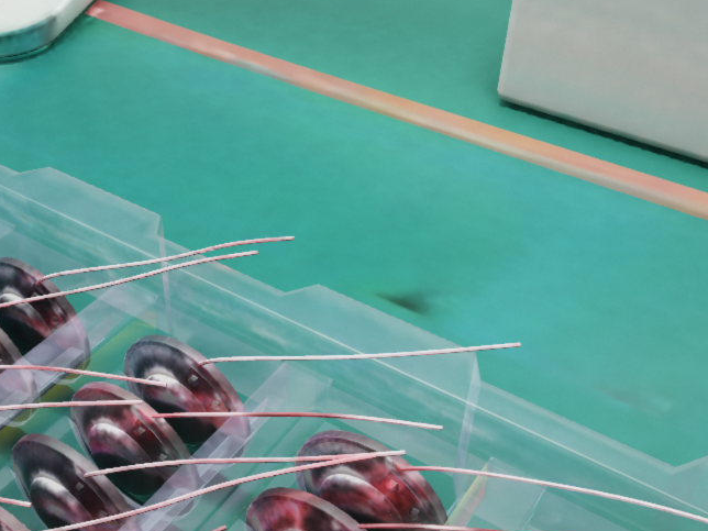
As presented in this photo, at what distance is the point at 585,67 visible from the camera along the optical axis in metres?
0.385

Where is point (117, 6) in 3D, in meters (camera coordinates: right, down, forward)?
(-0.121, -0.132, 0.479)

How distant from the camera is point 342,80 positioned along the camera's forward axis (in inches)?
16.75

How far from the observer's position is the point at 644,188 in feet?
1.209

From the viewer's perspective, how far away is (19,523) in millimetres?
185

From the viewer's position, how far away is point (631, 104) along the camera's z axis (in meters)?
0.383

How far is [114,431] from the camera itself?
21.7cm

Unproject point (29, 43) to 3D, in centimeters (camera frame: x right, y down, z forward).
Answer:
(-14.9, -10.2, 42.8)

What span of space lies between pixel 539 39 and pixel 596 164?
0.181ft

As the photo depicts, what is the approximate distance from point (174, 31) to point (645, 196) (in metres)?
0.233

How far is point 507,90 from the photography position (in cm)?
40.8

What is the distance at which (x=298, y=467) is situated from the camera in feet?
0.602

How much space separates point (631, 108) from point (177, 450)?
0.816 ft

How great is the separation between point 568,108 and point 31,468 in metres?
0.271

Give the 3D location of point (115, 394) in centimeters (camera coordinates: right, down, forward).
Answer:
(-5.5, 3.0, 21.3)

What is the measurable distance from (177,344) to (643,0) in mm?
229

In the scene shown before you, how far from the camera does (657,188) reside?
0.369 metres
